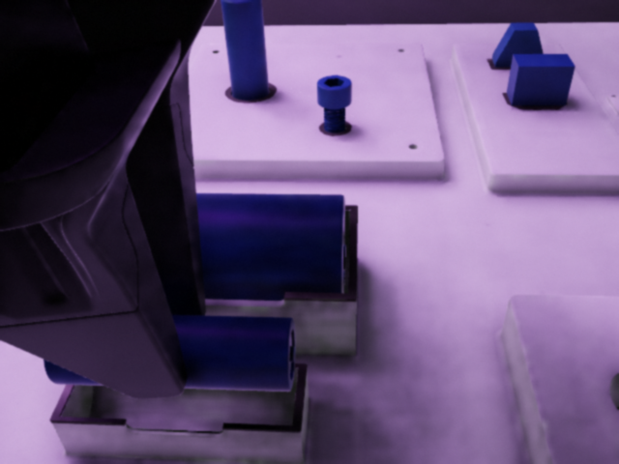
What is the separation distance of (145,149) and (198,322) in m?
0.037

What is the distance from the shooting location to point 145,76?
0.065 meters

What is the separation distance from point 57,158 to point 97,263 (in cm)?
3.0

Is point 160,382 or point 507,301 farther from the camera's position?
point 507,301

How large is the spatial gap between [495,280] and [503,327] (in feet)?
0.077

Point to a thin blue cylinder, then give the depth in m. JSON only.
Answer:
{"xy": [257, 363], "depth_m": 0.121}

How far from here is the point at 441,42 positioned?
1.068 feet

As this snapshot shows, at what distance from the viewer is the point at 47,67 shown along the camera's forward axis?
6.1cm

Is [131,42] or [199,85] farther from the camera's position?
[199,85]

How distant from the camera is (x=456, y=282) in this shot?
0.181 m

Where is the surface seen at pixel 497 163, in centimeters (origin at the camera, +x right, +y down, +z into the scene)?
(6.5, -2.4, 21.5)

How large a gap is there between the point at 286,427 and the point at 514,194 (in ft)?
0.412

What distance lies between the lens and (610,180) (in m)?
0.208

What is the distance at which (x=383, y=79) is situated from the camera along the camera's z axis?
272 mm

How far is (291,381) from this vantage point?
0.417ft

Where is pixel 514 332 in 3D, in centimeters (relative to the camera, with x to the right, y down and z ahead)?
(4.9, 2.4, 15.0)

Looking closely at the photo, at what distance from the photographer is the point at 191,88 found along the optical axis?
27.1 cm

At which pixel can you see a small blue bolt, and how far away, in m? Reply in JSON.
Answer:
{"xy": [327, 86], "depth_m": 0.225}

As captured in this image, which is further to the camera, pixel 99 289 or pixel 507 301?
pixel 507 301
